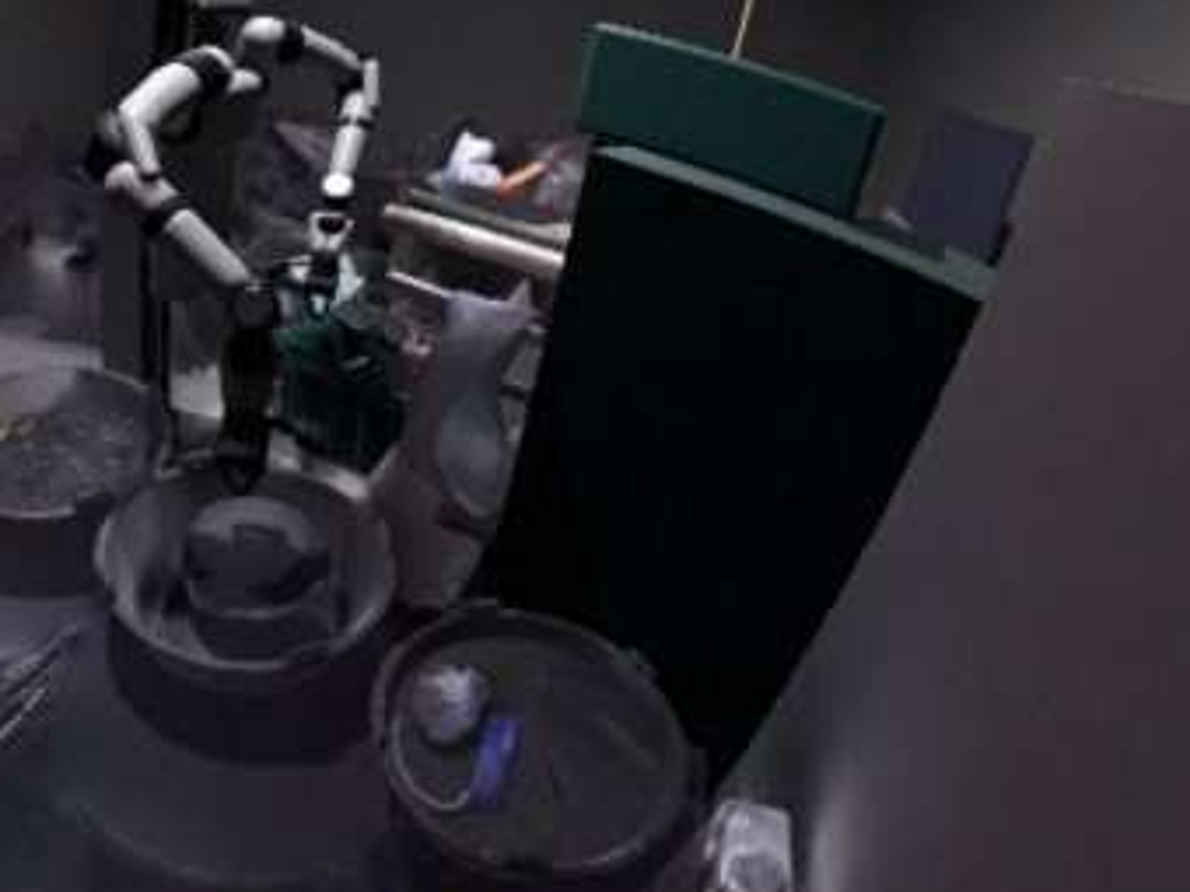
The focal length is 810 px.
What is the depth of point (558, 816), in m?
0.848
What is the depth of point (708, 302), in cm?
87.6
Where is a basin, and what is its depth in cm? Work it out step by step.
Position in the image: (425, 645)
Edges: (371, 696), (682, 799)
Size in pixels = √((682 − 371)² + (799 − 696)²) = 328 px
Real size ≈ 37.8 cm
Distance = focal length × real size ÷ size in pixels = 810 × 37.8 ÷ 328 = 93.3 cm
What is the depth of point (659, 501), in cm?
101.9
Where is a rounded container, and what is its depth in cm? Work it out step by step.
Position in the image: (278, 585)
Edges: (182, 559), (332, 559)
Size in pixels = 332 − 182 = 150 px
Real size ≈ 20.8 cm
Distance = focal length × real size ÷ size in pixels = 810 × 20.8 ÷ 150 = 112.3 cm
